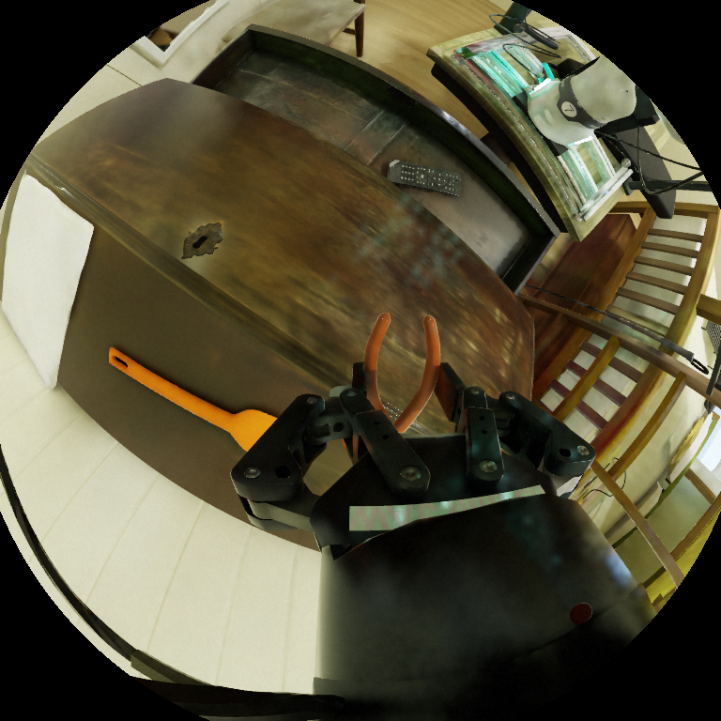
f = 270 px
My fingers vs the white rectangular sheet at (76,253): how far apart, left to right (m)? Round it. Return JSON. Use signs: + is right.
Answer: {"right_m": -0.35}
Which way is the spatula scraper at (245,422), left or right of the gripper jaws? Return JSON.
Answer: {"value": "left"}
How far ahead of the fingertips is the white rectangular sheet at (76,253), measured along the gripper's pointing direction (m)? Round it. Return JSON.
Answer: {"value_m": 0.05}
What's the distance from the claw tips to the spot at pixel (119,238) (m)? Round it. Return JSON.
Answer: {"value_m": 0.30}
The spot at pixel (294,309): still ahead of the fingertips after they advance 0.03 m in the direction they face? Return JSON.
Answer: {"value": true}
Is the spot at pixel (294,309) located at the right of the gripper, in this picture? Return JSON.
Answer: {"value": false}
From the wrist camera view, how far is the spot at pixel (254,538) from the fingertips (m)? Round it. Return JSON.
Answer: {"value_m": 0.36}
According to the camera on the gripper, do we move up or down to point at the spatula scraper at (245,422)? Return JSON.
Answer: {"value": "down"}
